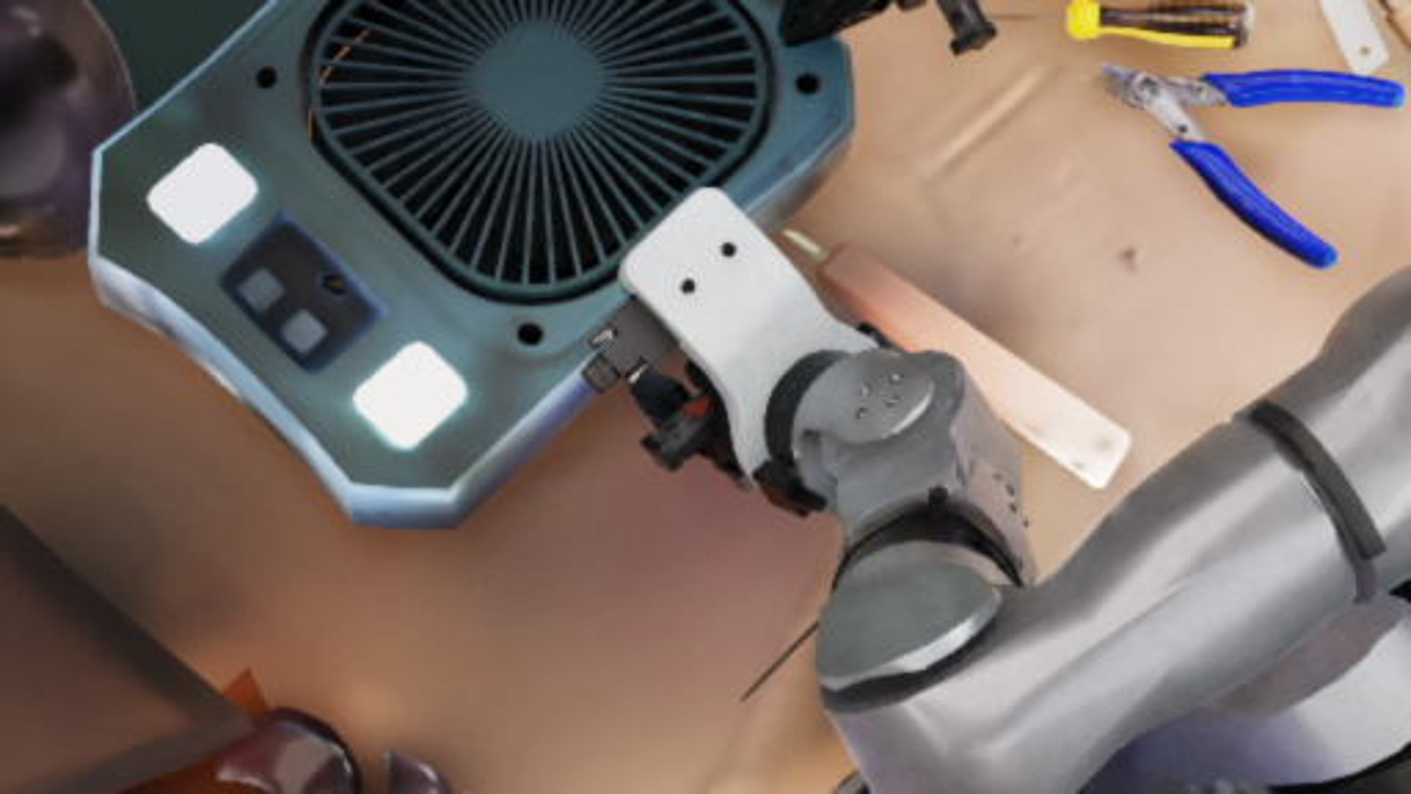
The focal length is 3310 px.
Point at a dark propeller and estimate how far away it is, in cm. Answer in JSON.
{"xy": [279, 756], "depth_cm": 123.8}
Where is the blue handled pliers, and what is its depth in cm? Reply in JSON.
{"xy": [1134, 92], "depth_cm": 134.1}
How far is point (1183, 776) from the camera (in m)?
1.40
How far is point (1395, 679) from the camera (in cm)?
130.1
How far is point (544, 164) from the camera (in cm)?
128.1
